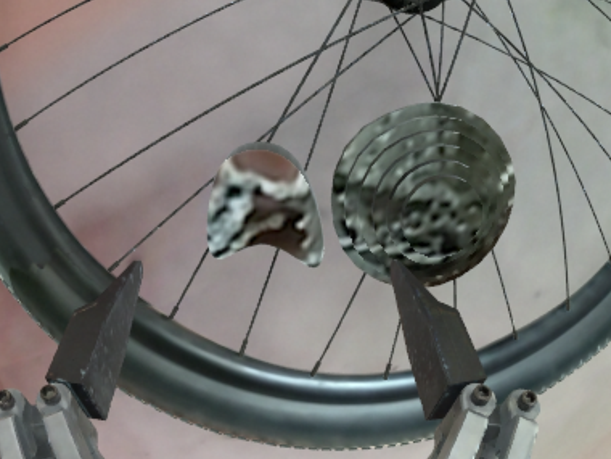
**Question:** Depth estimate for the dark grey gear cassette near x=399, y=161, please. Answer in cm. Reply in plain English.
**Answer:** Along the camera's viewing axis, the dark grey gear cassette near x=399, y=161 is 20.5 centimeters out.

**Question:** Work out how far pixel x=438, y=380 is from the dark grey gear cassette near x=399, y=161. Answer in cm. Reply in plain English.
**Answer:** Measured in 3D, the distance from pixel x=438, y=380 to the dark grey gear cassette near x=399, y=161 is 12.8 centimeters.

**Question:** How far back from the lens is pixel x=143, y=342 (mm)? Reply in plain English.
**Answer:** Pixel x=143, y=342 has a depth from the camera of 253 millimeters.

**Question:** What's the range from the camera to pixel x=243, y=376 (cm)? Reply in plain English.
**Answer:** The range from the camera to pixel x=243, y=376 is 27.3 centimeters.

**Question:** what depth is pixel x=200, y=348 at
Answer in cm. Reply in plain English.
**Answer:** From where the picture was taken, pixel x=200, y=348 is about 26.6 centimeters away.

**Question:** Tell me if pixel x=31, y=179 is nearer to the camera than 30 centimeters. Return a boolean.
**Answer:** True

